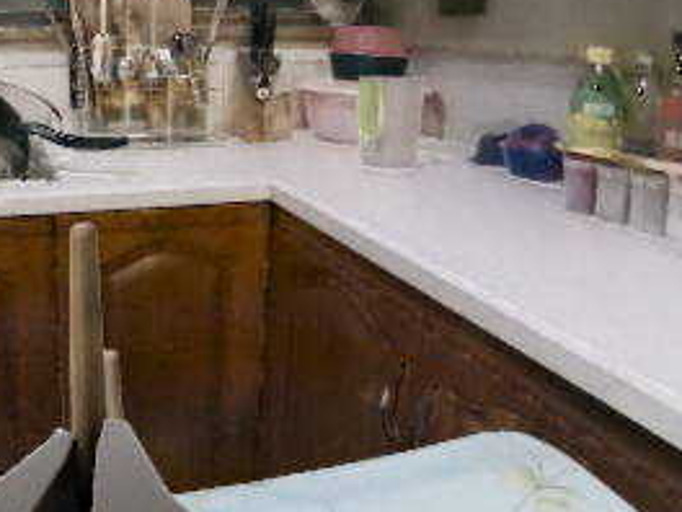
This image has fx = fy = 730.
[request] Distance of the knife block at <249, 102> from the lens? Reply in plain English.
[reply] Looks like 156 centimetres.
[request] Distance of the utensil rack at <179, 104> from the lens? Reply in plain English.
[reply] Looks like 150 centimetres.
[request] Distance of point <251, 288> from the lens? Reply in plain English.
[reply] Looks like 126 centimetres.
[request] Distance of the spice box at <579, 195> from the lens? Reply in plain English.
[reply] Looks like 106 centimetres.
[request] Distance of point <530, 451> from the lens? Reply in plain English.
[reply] Looks like 56 centimetres.
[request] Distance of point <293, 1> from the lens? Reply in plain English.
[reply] Looks like 192 centimetres.
